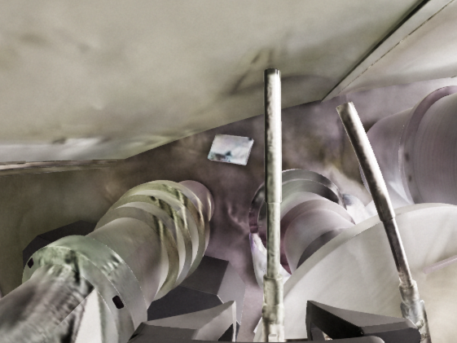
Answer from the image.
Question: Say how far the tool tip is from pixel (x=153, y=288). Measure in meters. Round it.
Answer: About 0.21 m from pixel (x=153, y=288).

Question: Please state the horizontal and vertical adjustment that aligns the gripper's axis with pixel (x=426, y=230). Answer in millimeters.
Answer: The alignment correction needed for pixel (x=426, y=230) in the gripper's own frame is 91 mm right and 41 mm up.

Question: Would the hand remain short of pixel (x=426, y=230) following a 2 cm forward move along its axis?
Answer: No

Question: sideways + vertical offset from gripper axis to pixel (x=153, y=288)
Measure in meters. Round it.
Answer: It's 0.13 m left and 0.06 m down in the gripper's frame.

